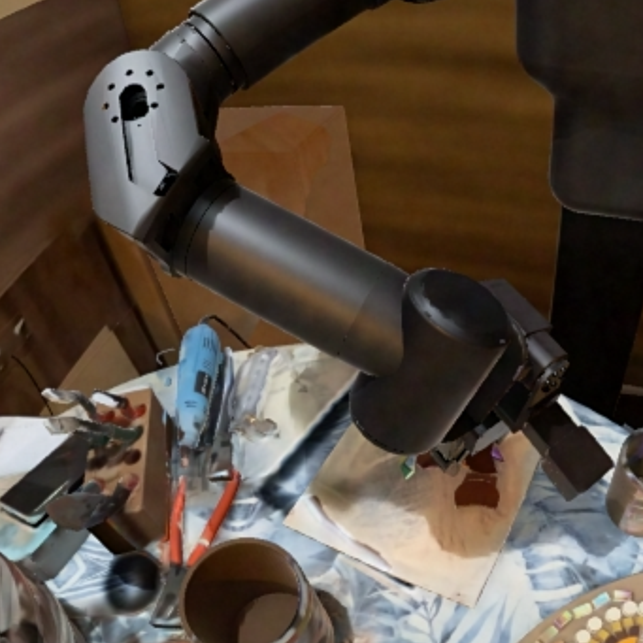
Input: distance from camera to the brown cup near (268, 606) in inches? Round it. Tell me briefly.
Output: From the viewpoint of this photo, the brown cup near (268, 606) is 21 inches away.
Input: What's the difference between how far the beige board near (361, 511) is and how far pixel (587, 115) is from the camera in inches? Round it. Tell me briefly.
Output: Subtracting the depth of pixel (587, 115) from that of the beige board near (361, 511) gives 5 inches.
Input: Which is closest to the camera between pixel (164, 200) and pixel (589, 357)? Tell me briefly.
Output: Looking at pixel (164, 200) and pixel (589, 357), the camera sits closer to pixel (164, 200).
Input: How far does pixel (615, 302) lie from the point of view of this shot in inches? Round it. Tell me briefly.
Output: Measured from the camera, pixel (615, 302) is 32 inches away.
